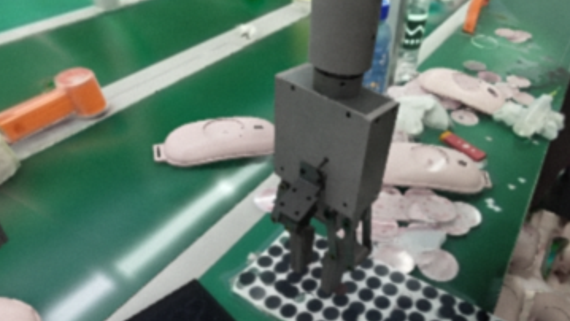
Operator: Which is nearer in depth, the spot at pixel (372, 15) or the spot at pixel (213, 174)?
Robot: Pretty sure it's the spot at pixel (372, 15).
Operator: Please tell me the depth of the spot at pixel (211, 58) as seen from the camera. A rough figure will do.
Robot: Somewhere near 93 cm.
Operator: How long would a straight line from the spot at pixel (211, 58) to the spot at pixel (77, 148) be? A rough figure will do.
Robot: Close to 35 cm.
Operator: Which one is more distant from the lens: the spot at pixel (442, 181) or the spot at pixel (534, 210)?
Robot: The spot at pixel (534, 210) is more distant.
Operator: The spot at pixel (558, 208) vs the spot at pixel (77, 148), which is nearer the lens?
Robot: The spot at pixel (77, 148), I think.
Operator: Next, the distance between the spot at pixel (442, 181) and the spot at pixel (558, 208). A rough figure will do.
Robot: Looks like 109 cm.
